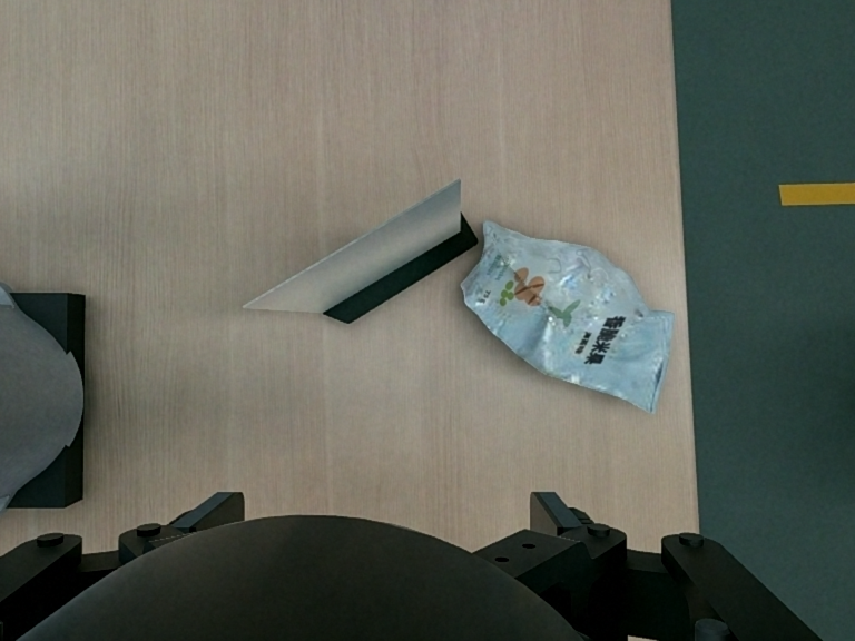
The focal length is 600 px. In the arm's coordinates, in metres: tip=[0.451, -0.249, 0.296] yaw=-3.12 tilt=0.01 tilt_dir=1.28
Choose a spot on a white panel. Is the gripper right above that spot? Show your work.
White panel: at (349, 291)
Going straight down, the gripper lands at: (414, 402)
Gap right in the picture ~ -0.048 m
Gap up in the picture ~ 0.090 m
Picture right, in the arm's axes = (cos(yaw), sin(yaw)) = (cos(-3.12), sin(-3.12)) = (-1.000, -0.022)
Picture up, in the arm's axes = (-sin(yaw), cos(yaw)) = (0.022, -1.000)
Move = gap right * picture right + gap up * picture up = -0.048 * (-1.000, -0.022) + 0.090 * (0.022, -1.000) = (0.050, -0.089) m
New position = tip + move = (0.451, -0.249) + (0.050, -0.089) = (0.501, -0.338) m
Distance to move = sqrt(0.050**2 + (-0.089)**2) = 0.102 m
Lined up (within 0.02 m)? 0.102 >= 0.02, so no
